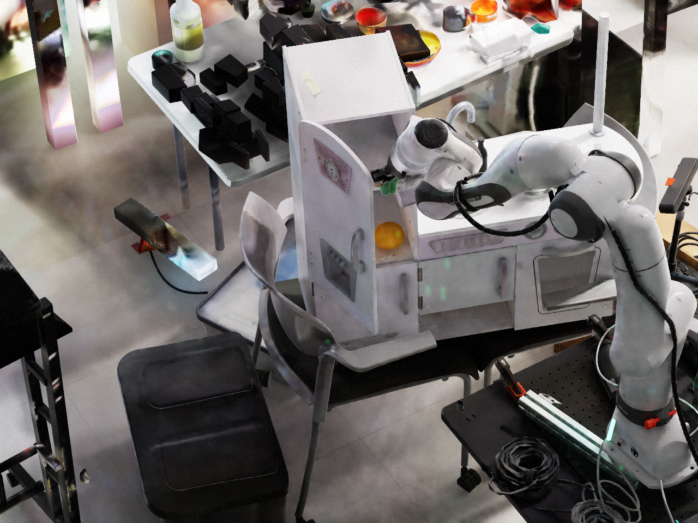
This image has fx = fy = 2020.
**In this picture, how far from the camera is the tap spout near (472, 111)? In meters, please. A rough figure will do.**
4.9

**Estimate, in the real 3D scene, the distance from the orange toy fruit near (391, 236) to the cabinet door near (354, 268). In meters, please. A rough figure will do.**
0.3

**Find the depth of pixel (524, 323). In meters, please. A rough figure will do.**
5.0

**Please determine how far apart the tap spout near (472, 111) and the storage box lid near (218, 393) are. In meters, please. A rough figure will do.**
1.0

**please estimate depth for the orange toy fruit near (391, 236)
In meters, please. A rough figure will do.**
4.8

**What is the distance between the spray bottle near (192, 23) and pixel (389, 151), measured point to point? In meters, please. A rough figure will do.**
1.1

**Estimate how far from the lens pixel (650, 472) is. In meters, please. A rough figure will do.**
4.3

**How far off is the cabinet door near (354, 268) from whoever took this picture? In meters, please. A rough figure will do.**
4.5

